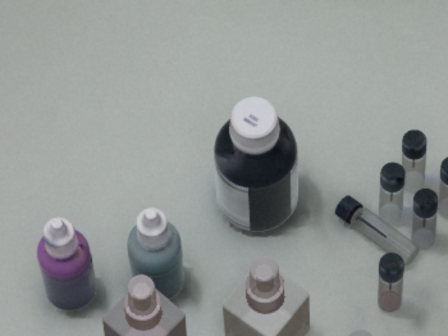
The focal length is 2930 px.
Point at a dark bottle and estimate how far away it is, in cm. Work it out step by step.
Pixel: (260, 186)
Opposite edges: (215, 177), (298, 172)
Span in the image = √((298 − 215)² + (177 − 172)²) = 83 px
Real span ≈ 4.8 cm
Distance from the camera = focal length × real span ÷ span in the image = 2930 × 4.8 ÷ 83 = 169.4 cm
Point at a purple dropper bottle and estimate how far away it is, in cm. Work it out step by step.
Pixel: (68, 291)
Opposite edges: (41, 276), (93, 266)
Span in the image = √((93 − 41)² + (276 − 266)²) = 53 px
Real span ≈ 3.1 cm
Distance from the camera = focal length × real span ÷ span in the image = 2930 × 3.1 ÷ 53 = 171.4 cm
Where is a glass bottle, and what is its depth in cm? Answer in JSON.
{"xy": [133, 334], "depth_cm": 166.6}
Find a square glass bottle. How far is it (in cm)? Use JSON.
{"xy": [243, 310], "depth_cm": 167.0}
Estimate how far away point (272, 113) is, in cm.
166.6
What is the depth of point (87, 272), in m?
1.697
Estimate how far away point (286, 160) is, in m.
1.688
